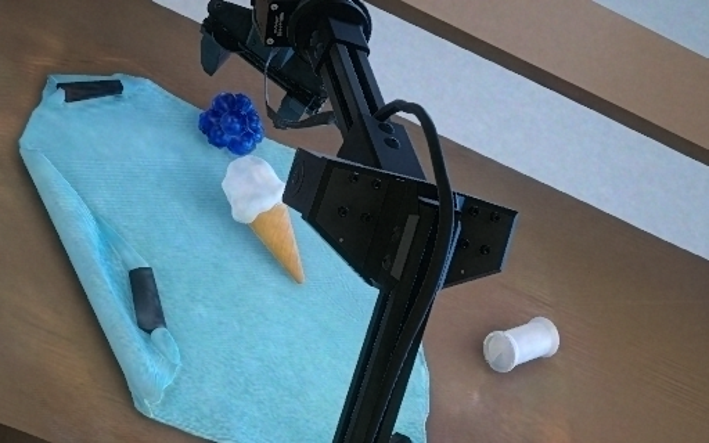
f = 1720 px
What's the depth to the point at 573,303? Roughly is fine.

The depth at the point at 573,303 is 1.30 m.

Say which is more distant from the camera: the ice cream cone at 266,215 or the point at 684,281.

Of the pair the ice cream cone at 266,215 and the point at 684,281, the one farther out is the point at 684,281.

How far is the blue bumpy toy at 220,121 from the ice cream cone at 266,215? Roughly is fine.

The segment joining the blue bumpy toy at 220,121 and the ice cream cone at 266,215 has a length of 0.09 m.

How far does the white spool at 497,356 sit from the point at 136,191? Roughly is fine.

The point at 136,191 and the white spool at 497,356 sit about 0.27 m from each other.

